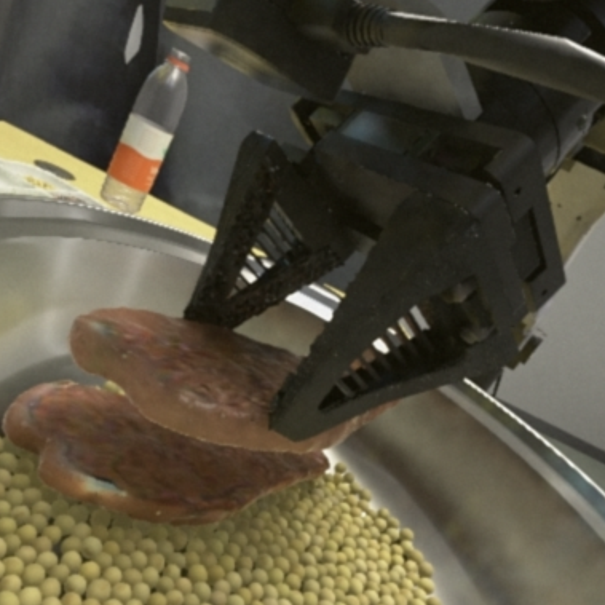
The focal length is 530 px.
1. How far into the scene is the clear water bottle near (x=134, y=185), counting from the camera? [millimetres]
743 millimeters
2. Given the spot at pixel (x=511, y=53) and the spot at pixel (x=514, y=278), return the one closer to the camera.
the spot at pixel (x=511, y=53)
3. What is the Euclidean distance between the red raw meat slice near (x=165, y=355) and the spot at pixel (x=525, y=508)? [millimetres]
179 millimeters
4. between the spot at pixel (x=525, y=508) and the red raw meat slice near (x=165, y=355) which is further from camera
the spot at pixel (x=525, y=508)
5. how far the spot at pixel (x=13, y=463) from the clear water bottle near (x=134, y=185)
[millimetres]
631 millimeters
